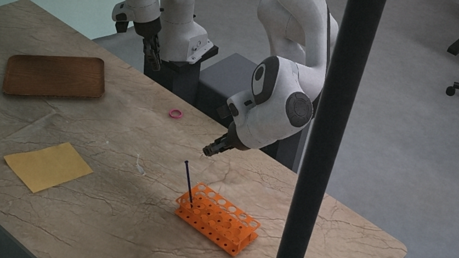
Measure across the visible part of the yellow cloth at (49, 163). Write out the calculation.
Actual size ~ 16.8 cm
Edge pixels: (17, 175), (78, 154)
Apparent size = sqrt((78 - 17)**2 + (175 - 154)**2) = 65 px
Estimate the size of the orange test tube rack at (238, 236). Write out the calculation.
Actual size ~ 21.1 cm
Edge pixels: (184, 193), (250, 242)
Apparent size = sqrt((250 - 184)**2 + (242 - 193)**2) = 82 px
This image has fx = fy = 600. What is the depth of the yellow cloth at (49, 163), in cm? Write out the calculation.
Distance = focal length * actual size / apparent size = 600 * 16.8 / 65 = 155.1 cm
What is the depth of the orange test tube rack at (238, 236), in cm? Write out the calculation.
Distance = focal length * actual size / apparent size = 600 * 21.1 / 82 = 154.4 cm
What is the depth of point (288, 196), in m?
1.699
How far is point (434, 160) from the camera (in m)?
3.187
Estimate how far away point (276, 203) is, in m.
1.671
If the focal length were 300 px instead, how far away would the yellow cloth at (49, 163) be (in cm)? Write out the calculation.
Distance = focal length * actual size / apparent size = 300 * 16.8 / 65 = 77.5 cm
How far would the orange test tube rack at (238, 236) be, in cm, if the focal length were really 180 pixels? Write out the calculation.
Distance = focal length * actual size / apparent size = 180 * 21.1 / 82 = 46.3 cm
